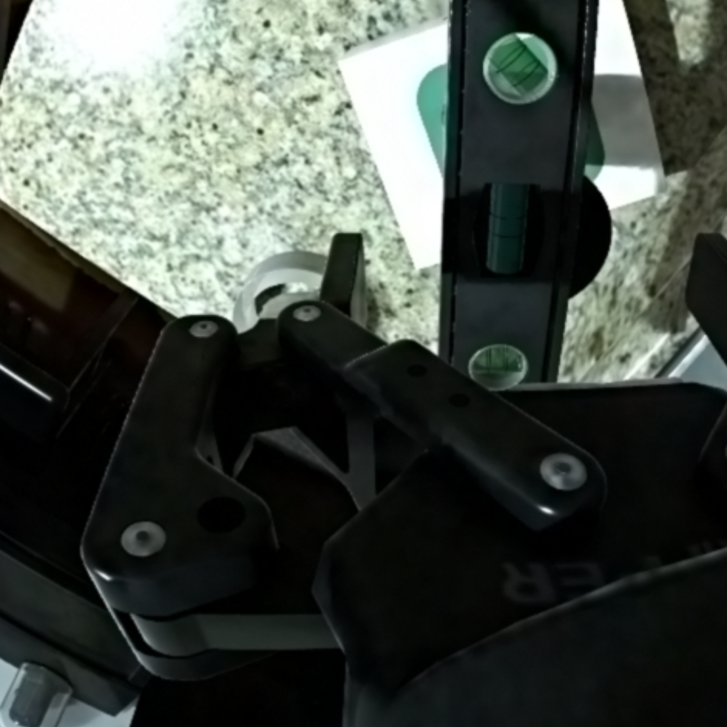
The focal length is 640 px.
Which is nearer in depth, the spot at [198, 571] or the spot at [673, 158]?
the spot at [198, 571]
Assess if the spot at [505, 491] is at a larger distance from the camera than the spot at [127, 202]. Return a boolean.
false
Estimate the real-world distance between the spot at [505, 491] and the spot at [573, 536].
roughly 0.4 inches
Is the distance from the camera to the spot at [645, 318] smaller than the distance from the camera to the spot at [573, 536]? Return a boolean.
false
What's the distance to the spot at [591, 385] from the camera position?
roughly 3.9 inches
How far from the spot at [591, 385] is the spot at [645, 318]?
roughly 11.7 inches
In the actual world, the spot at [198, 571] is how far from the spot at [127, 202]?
roughly 17.4 inches
